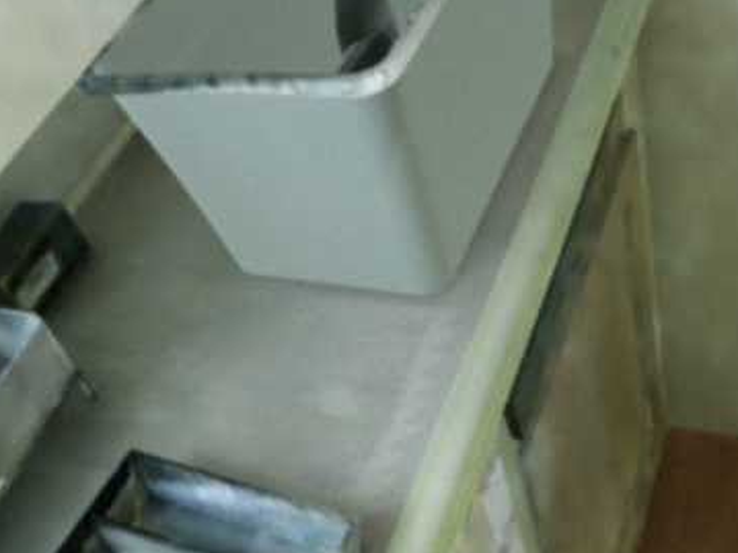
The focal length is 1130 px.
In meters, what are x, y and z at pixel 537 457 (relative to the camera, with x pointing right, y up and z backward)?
(0.166, -0.178, -1.103)

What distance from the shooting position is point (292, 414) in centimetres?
92.2

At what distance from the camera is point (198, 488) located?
0.85 metres

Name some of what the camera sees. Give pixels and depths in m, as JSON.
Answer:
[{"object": "cabinet door", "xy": [605, 387], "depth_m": 1.396}]

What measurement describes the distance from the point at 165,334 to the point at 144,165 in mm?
268

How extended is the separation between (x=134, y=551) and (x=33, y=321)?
8.33 inches

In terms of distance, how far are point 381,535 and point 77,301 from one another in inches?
16.97

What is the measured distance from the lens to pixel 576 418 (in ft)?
4.18

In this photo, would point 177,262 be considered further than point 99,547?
Yes

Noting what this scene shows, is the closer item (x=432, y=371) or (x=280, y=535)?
(x=280, y=535)

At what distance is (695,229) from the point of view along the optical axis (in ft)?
5.08

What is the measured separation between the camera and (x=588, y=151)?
1075 mm

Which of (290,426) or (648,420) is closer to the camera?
(290,426)

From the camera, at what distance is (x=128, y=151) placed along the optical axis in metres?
1.25

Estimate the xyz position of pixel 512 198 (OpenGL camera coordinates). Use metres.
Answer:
(0.133, 0.072, -1.044)

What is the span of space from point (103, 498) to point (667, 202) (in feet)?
3.12

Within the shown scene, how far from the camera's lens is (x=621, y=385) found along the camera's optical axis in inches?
58.56

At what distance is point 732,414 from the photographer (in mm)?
1803
